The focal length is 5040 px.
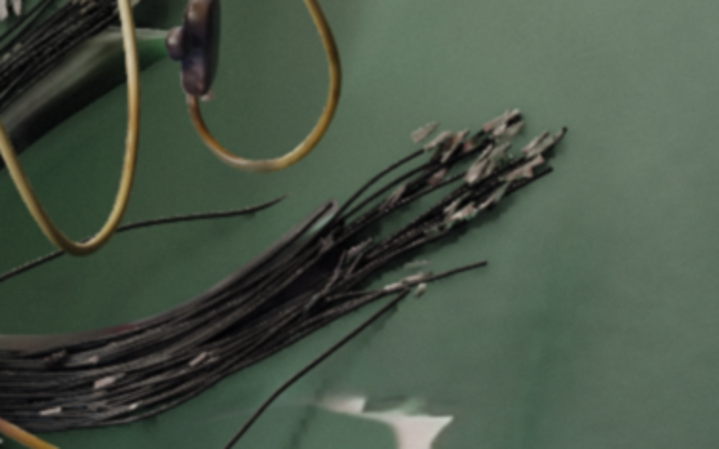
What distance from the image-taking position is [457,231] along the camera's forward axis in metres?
3.662

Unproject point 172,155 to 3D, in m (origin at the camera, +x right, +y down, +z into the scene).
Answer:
(-0.144, -0.053, 3.863)

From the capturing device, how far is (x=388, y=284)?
11.936ft

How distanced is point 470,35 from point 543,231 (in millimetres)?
280

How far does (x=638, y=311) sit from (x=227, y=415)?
11.98 inches

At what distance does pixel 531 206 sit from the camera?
11.993ft

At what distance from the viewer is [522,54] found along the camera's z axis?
381.5 centimetres

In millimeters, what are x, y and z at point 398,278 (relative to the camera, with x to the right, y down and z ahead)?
(28, 39, 3640)

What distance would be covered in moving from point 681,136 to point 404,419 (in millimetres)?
325

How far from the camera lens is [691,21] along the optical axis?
3.774 m

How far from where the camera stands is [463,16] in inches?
152.89

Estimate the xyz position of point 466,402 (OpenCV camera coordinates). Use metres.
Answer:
(0.075, 0.123, 3.498)

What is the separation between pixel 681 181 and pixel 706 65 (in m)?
0.138

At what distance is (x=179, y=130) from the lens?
388.7 cm

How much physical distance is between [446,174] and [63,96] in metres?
0.379

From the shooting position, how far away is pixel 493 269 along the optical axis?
3611mm

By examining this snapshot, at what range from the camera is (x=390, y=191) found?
372.9cm

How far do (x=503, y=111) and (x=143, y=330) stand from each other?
32.1cm
